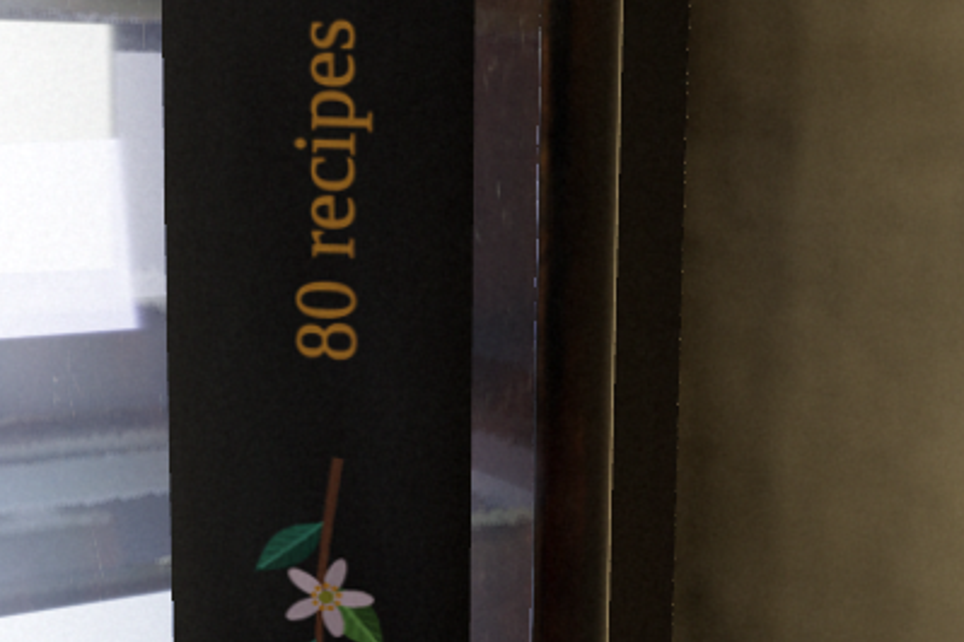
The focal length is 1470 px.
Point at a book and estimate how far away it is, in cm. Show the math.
Location: (341, 32)
Edges: (172, 537), (471, 537)
Apparent size = 471 − 172 = 299 px
True size ≈ 2.6 cm
Depth = focal length × true size ÷ apparent size = 1470 × 2.6 ÷ 299 = 12.8 cm
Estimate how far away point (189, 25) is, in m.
0.125
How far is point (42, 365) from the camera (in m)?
0.578
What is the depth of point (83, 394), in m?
0.535
